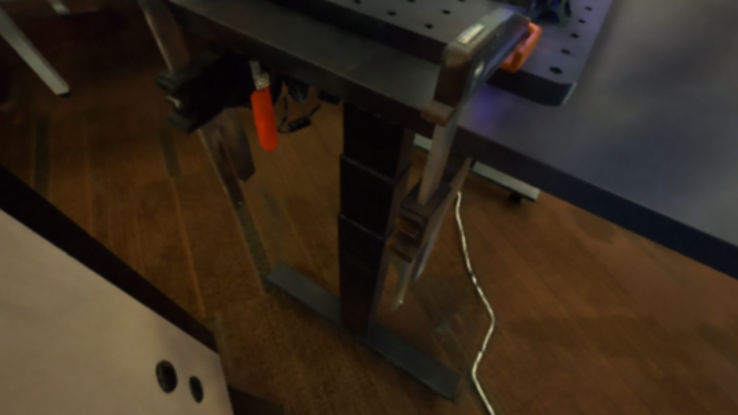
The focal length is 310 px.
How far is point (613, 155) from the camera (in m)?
0.15
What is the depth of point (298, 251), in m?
1.04
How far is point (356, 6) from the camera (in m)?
0.19
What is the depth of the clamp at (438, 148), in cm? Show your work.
Real span ~ 13.6 cm
Endpoints: (387, 250), (509, 9)
Span in the image = sqrt((509 - 387)**2 + (250 - 9)**2) = 270 px
Depth = focal length * real span / span in the image = 310 * 13.6 / 270 = 15.6 cm
